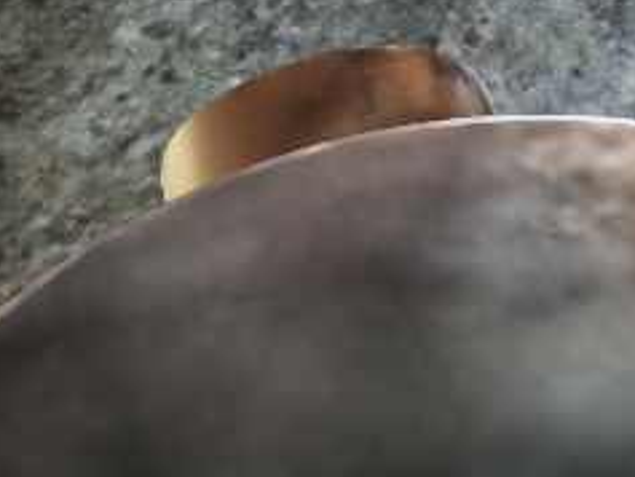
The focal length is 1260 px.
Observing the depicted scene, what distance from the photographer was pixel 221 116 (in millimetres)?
156

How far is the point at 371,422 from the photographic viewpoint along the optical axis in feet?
0.381

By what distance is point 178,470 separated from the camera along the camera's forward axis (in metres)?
0.115

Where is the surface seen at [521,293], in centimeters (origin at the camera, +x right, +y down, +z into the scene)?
(2.0, 0.5, 12.3)

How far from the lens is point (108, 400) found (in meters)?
0.118

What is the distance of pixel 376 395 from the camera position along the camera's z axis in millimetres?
117

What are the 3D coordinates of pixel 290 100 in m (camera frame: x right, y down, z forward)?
(-0.003, -0.017, 0.152)

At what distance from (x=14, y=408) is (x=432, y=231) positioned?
4.3 centimetres

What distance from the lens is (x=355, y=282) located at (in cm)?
12.3

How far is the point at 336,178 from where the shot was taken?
0.423ft

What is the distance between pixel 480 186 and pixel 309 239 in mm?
19

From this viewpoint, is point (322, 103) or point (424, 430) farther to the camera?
point (322, 103)

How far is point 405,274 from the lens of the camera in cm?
12.3

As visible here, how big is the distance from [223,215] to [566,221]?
35 mm

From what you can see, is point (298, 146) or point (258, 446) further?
point (298, 146)

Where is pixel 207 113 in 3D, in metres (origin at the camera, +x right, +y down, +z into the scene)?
(-0.014, -0.016, 0.157)

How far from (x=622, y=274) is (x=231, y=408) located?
0.133 feet

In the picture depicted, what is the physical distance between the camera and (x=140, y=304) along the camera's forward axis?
0.122 m

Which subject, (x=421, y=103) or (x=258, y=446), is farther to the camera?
(x=421, y=103)
